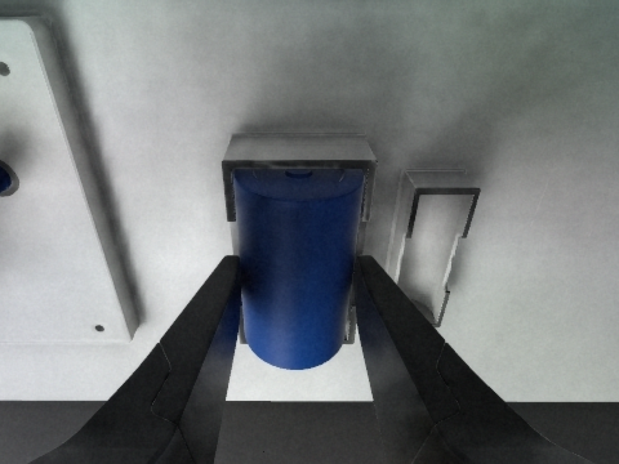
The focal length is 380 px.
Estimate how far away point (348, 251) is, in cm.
9.8
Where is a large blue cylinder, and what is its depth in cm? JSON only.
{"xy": [304, 235], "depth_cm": 8.8}
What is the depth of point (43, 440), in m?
0.211
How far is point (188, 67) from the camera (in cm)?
10.1
